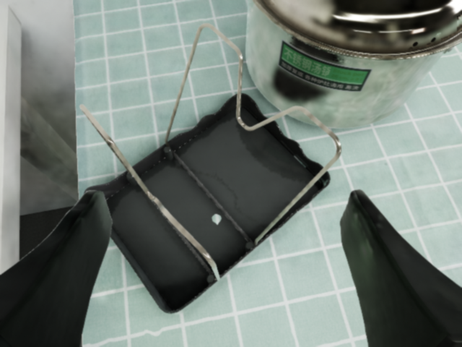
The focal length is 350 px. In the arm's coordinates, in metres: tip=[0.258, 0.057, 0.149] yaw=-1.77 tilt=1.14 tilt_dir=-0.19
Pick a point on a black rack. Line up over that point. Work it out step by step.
Black rack: pixel (189, 181)
Going straight down, the gripper lands at: (228, 270)
Gap right in the image ~ -0.041 m
Gap up in the image ~ 0.089 m
Image right, in the arm's axes = (cos(yaw), sin(yaw)) = (cos(-1.77), sin(-1.77)) = (-0.198, -0.980)
Image up, in the arm's axes = (-sin(yaw), cos(yaw)) = (0.980, -0.198)
Move = gap right * image right + gap up * image up = -0.041 * (-0.198, -0.980) + 0.089 * (0.980, -0.198) = (0.095, 0.023) m
Target = tip + move = (0.258, 0.057) + (0.095, 0.023) = (0.353, 0.080) m
Length of the move = sqrt(0.095**2 + 0.023**2) = 0.098 m
Lined up before the move (within 0.02 m)? 0.098 >= 0.02, so no
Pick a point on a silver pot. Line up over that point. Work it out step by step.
Silver pot: pixel (351, 88)
Going straight down, the gripper lands at: (228, 270)
Gap right in the image ~ 0.111 m
Gap up in the image ~ 0.149 m
Image right, in the arm's axes = (cos(yaw), sin(yaw)) = (cos(-1.77), sin(-1.77)) = (-0.198, -0.980)
Image up, in the arm's axes = (-sin(yaw), cos(yaw)) = (0.980, -0.198)
Move = gap right * image right + gap up * image up = 0.111 * (-0.198, -0.980) + 0.149 * (0.980, -0.198) = (0.124, -0.138) m
Target = tip + move = (0.258, 0.057) + (0.124, -0.138) = (0.382, -0.081) m
Length of the move = sqrt(0.124**2 + (-0.138)**2) = 0.186 m
Lined up before the move (within 0.02 m)? 0.186 >= 0.02, so no
